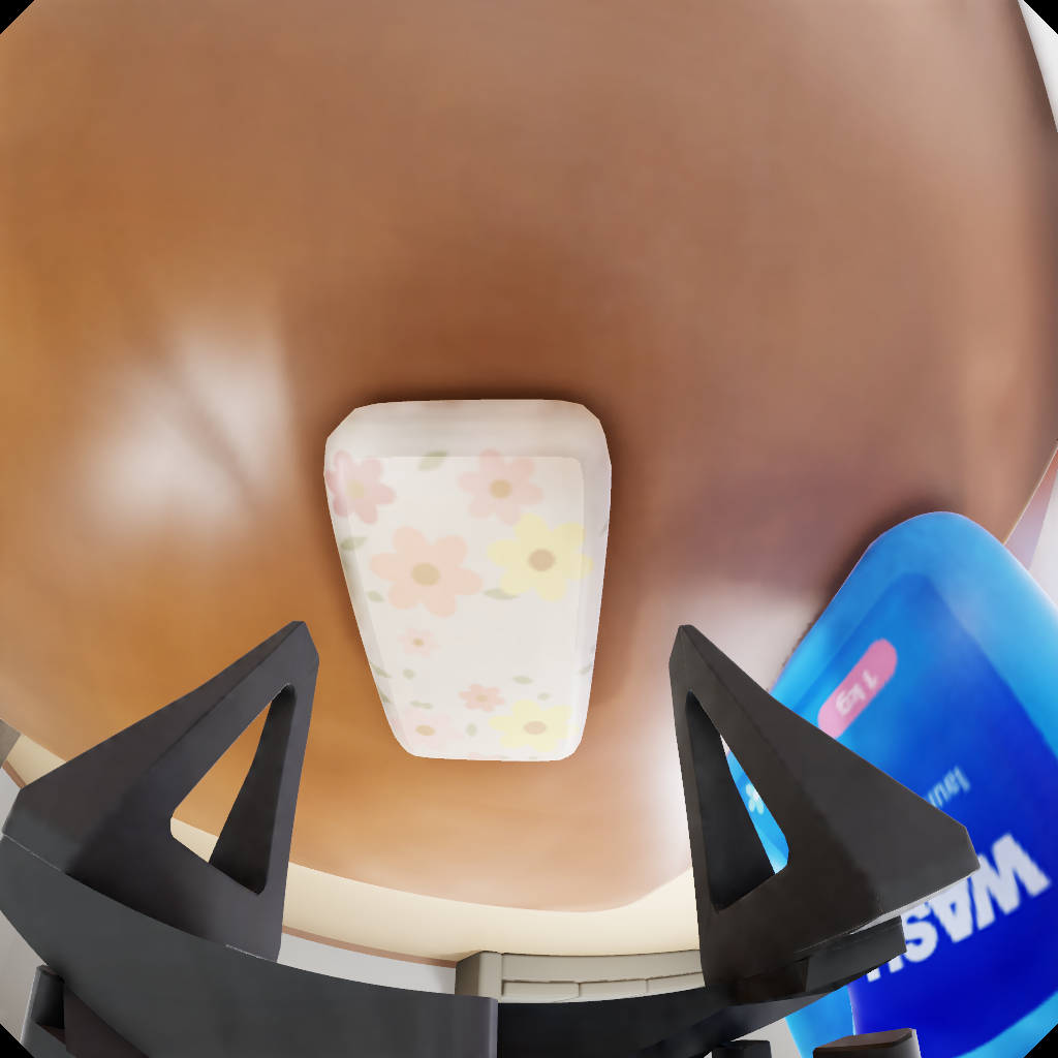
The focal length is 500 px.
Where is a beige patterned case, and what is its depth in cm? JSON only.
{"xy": [483, 652], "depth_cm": 11.4}
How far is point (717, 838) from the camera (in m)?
0.082
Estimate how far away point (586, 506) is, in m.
0.094
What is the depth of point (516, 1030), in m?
0.053
